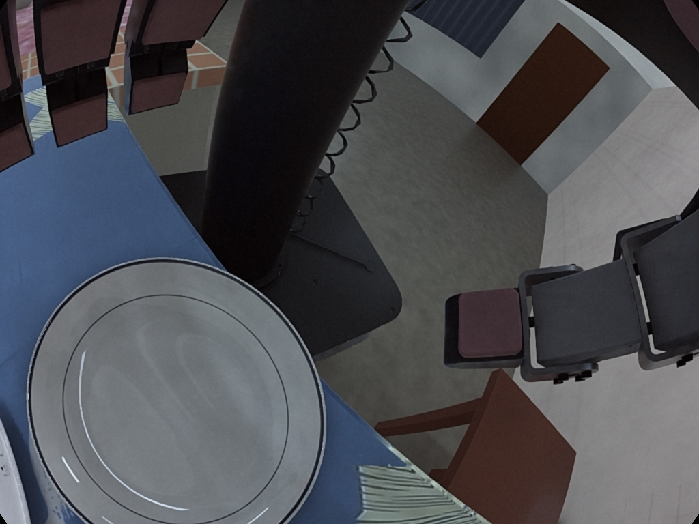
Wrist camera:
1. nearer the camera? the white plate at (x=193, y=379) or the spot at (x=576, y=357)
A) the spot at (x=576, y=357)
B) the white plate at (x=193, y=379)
A)
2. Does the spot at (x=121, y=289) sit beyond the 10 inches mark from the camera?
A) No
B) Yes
A)
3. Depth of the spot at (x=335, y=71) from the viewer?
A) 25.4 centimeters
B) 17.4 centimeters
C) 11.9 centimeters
A)
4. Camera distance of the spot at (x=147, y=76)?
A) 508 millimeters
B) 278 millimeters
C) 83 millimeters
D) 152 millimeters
C)
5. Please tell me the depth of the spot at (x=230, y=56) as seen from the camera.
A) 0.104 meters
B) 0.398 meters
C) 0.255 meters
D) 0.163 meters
C)
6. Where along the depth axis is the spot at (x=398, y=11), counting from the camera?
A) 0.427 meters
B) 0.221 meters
B)
